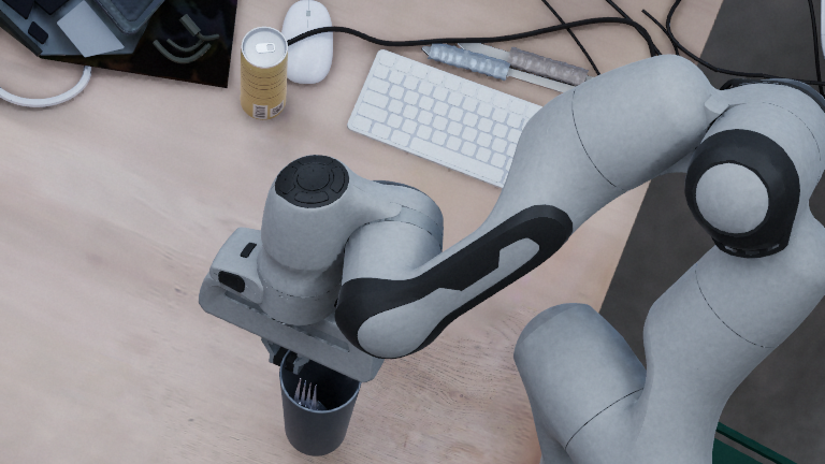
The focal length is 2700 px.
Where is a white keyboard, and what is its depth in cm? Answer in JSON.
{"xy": [485, 140], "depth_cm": 314.1}
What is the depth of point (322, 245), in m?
2.61
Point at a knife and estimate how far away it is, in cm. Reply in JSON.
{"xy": [476, 64], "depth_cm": 317.9}
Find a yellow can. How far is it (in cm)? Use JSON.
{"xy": [258, 96], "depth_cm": 308.5}
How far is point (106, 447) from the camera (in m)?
2.96
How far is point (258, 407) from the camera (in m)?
2.99
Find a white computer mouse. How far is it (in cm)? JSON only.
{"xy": [303, 59], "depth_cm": 315.6}
